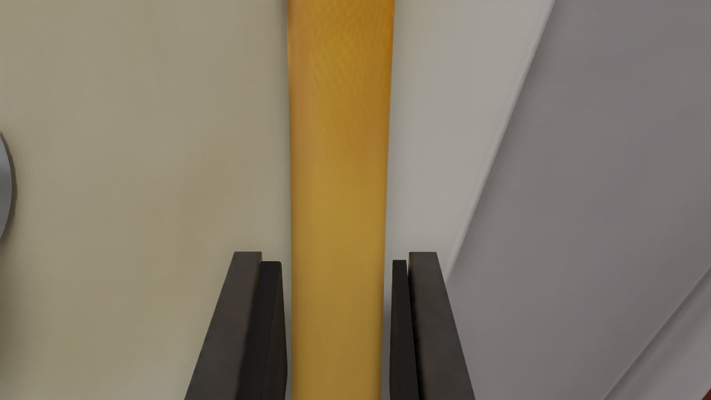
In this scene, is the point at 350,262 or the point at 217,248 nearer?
the point at 350,262

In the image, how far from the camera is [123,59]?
0.165 meters

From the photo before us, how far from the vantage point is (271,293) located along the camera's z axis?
113 millimetres

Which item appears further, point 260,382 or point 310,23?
point 310,23

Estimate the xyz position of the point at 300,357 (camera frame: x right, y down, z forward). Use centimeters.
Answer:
(-0.9, 2.5, 12.6)

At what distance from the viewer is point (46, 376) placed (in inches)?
6.36

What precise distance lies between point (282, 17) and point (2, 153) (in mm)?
62

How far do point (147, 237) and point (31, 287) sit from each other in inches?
1.00

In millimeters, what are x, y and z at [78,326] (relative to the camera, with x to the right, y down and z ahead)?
(-56, 25, 162)

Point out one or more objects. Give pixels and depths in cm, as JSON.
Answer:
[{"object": "yellow-orange wooden utensil", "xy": [326, 285], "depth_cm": 12.5}]

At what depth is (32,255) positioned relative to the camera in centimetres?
16.3

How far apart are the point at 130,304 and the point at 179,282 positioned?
0.011 meters

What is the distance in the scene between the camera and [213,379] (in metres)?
0.097

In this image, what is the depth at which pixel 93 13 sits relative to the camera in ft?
0.543

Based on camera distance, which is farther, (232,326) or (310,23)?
(310,23)

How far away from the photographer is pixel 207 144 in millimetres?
164

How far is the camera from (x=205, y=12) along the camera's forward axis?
0.543 ft
